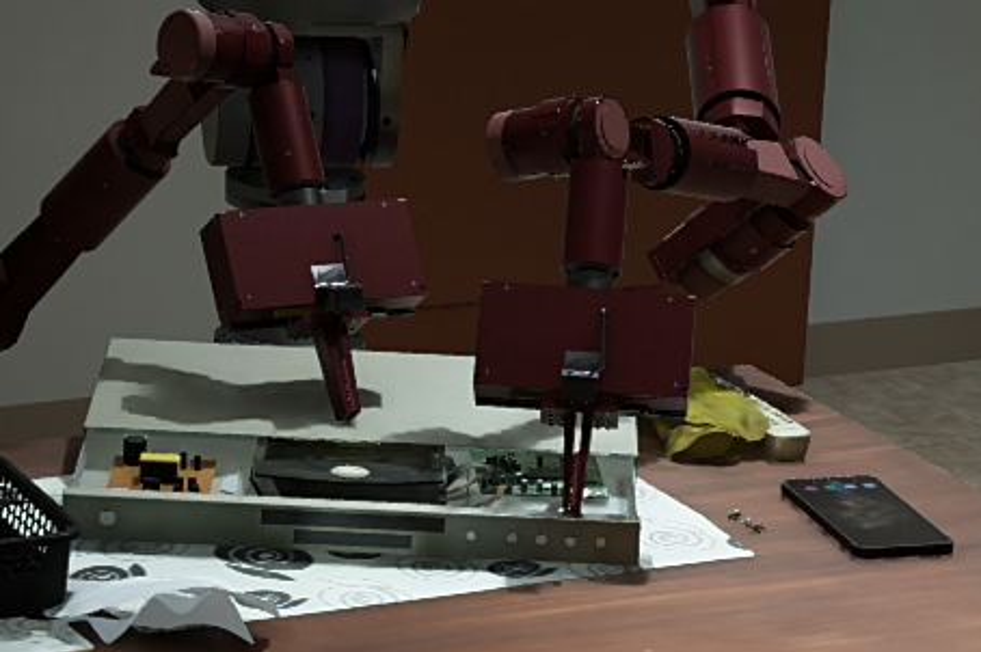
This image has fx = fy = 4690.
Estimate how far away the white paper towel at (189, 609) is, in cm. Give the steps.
Real size ≈ 16.5 cm
Opposite edges: (45, 609), (278, 609)
Apparent size = 278 - 45 = 233 px
Distance from the camera = focal length * real size / apparent size = 4690 * 16.5 / 233 = 332.1 cm
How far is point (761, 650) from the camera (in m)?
3.382
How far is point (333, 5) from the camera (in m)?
4.034
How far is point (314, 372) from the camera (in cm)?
380.2
